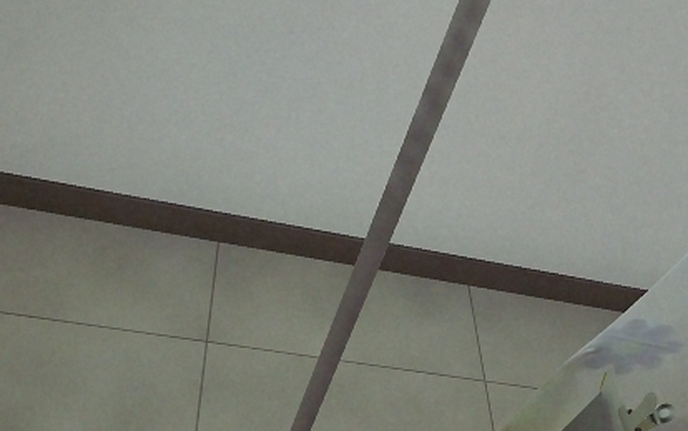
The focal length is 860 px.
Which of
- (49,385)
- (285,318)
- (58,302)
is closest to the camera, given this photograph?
(49,385)

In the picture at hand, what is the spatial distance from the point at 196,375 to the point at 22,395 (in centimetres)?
30.6

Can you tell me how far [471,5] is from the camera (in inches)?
24.47

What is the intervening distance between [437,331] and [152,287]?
62.6 centimetres

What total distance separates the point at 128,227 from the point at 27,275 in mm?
247

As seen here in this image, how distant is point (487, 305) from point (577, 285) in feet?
0.777

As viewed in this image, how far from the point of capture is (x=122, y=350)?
166.5cm

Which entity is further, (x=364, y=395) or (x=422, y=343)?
(x=422, y=343)

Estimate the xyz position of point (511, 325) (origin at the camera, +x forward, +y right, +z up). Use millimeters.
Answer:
(1996, 393, -258)

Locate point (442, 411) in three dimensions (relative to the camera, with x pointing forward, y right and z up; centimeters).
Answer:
(175.2, 20.4, -40.5)

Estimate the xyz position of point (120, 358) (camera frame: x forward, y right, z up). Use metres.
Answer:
(1.650, -0.420, -0.270)

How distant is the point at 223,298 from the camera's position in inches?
71.89

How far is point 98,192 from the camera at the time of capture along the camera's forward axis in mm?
1846

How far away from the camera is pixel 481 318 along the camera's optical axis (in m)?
1.986

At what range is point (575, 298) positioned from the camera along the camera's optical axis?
2098 mm

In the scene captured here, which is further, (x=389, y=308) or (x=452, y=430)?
(x=389, y=308)

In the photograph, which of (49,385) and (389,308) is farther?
(389,308)

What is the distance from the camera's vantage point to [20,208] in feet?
6.119

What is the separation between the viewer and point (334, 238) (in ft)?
6.382

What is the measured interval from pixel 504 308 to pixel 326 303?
0.445 metres

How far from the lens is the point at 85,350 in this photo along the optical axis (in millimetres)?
1644

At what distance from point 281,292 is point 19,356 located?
1.777 ft

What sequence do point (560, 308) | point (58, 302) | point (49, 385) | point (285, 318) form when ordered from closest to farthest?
point (49, 385) < point (58, 302) < point (285, 318) < point (560, 308)
